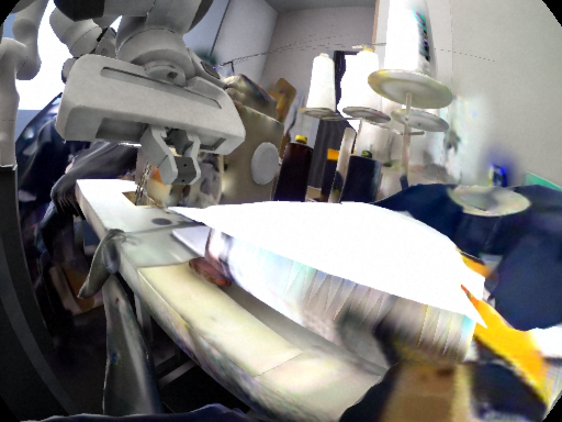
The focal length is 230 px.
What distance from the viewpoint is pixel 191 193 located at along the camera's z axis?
0.357m

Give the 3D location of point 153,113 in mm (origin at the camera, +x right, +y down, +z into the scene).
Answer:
(-100, -76, 151)

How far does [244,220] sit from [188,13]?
0.233m

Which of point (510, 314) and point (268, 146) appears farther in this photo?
point (268, 146)

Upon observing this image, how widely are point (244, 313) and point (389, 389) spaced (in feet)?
0.375

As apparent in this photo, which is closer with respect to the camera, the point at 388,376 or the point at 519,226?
the point at 388,376

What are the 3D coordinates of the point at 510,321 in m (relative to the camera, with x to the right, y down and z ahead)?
(0.192, 0.092, 0.108)

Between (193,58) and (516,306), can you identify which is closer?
(516,306)

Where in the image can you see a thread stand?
(389,81)

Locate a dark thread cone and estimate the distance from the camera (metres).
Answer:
(301, 154), 0.546 metres

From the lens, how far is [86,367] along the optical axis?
526 millimetres

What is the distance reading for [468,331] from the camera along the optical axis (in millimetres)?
91

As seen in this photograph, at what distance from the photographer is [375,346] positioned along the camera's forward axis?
118mm

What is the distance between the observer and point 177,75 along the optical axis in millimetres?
181

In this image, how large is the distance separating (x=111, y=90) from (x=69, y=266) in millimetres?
1037

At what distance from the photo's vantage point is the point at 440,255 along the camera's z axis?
0.193m

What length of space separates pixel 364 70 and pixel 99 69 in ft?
1.910

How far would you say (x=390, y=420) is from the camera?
6.5 cm

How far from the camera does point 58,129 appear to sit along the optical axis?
3.96 inches
